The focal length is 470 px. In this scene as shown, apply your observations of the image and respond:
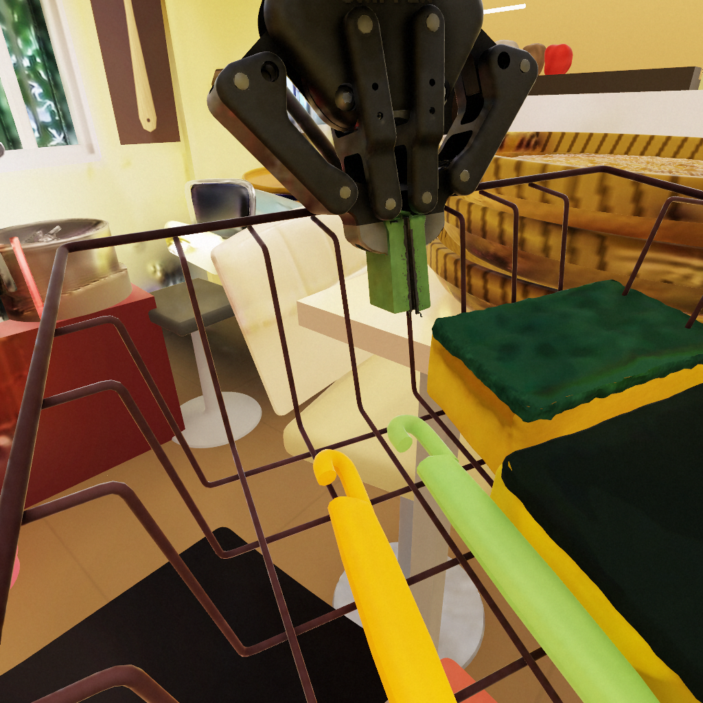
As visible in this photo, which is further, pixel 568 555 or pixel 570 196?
pixel 570 196

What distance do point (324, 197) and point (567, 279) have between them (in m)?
0.242

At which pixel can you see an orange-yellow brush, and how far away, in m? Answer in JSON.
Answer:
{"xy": [397, 623], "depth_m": 0.111}

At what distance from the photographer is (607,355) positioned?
0.578ft

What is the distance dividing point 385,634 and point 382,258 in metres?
0.134

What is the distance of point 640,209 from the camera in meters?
0.282

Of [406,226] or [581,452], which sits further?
[406,226]

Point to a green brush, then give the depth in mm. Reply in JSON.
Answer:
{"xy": [550, 602], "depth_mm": 111}

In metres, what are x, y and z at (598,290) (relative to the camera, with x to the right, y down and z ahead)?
(0.116, -0.029, 0.221)

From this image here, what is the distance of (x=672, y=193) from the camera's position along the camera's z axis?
0.271 m

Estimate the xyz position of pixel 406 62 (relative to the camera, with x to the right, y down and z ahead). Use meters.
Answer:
(0.020, -0.104, 0.168)

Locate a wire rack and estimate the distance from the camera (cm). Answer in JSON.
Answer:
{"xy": [12, 519], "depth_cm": 7.3}

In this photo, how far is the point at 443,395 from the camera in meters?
0.201

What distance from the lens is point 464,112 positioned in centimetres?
20.0

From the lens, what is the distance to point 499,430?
0.553ft

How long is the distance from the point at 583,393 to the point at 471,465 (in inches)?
1.94

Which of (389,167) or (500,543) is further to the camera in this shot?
(389,167)

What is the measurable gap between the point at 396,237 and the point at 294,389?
7.3cm

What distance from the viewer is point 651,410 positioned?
151 mm

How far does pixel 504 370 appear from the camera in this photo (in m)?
0.169
